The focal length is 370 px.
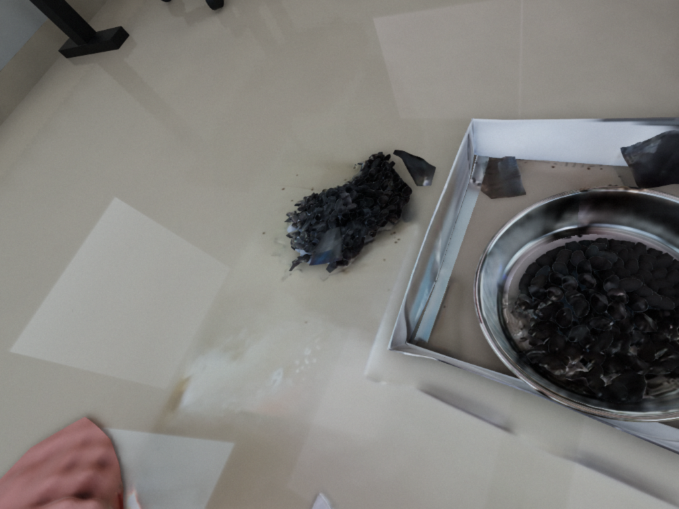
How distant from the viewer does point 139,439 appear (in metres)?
0.503

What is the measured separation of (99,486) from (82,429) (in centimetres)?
9.6

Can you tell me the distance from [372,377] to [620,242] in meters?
0.285

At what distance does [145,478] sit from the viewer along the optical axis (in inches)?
18.58

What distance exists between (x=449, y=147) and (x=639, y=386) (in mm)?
345

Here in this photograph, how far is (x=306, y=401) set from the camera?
0.433 metres

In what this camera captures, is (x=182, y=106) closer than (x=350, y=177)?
No

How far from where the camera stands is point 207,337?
0.537m

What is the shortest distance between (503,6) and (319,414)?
677 millimetres

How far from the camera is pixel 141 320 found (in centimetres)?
60.9

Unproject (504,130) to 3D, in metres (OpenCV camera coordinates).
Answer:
(0.202, -0.151, 0.453)

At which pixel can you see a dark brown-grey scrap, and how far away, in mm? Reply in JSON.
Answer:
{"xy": [500, 185], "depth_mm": 453}

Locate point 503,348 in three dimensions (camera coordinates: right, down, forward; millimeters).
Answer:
(149, 86, 337)

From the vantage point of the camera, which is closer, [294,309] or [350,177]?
[294,309]

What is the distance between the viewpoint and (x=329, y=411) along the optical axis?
1.365ft

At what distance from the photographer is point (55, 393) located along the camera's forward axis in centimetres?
61.2

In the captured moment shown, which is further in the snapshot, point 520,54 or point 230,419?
point 520,54

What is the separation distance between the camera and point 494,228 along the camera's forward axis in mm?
434
